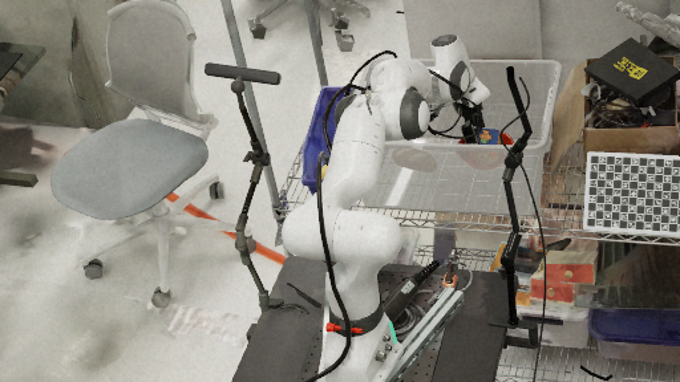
Camera distance of the grey chair near (149,60)?
A) 3.96 metres
B) 1.95 metres
Answer: A) 3.96 metres
How far is the grey chair near (149,60) away from the dark grey cylinder near (411,288)?
A) 2.47 metres
B) 1.61 metres
C) 0.68 metres
D) 1.05 metres
Answer: B) 1.61 metres
What's the range from the camera to the dark grey cylinder near (411,288)?
A) 4.59 metres
B) 0.98 metres
C) 1.64 metres
D) 2.75 metres
Answer: D) 2.75 metres
What's the depth of the point at (604,85) in this frame?
A) 13.51 metres
B) 6.47 metres
C) 3.10 metres
Answer: C) 3.10 metres
Which of these two is further from the camera: the point at (134,183), the point at (377,104)?
A) the point at (134,183)
B) the point at (377,104)
Answer: A) the point at (134,183)
